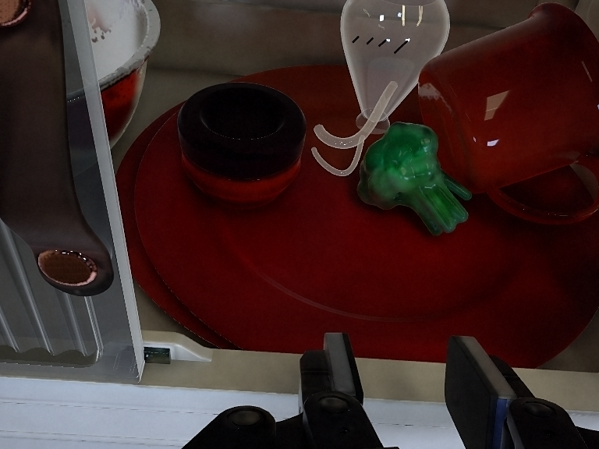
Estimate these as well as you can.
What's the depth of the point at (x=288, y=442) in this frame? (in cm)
I'd estimate 11.5 cm.

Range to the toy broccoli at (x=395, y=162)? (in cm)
28.8 cm.

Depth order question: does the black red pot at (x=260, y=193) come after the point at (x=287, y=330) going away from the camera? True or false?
true

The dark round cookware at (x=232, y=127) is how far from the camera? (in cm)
It's 29.9 cm away.

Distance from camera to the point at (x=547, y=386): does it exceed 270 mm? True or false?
false

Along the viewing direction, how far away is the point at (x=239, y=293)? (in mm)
The camera is 262 mm from the point at (x=239, y=293).

